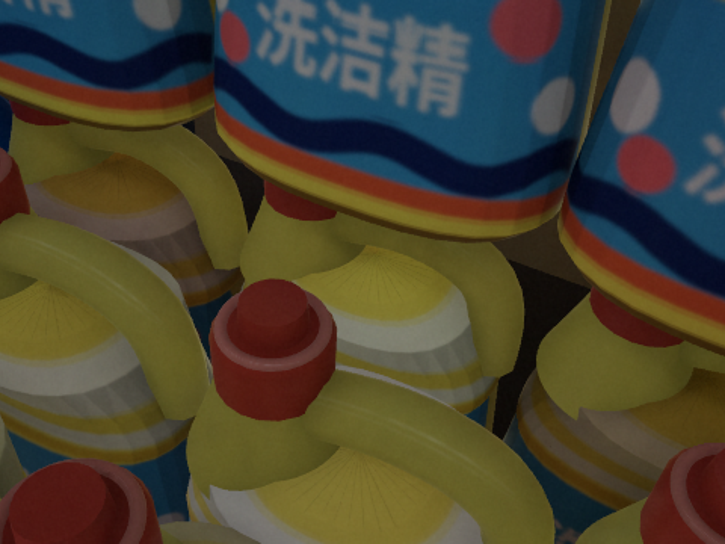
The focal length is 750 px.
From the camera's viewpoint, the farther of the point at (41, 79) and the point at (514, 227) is the point at (41, 79).
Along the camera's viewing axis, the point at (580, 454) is 31.0 cm out.
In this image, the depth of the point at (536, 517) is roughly 23.6 cm.
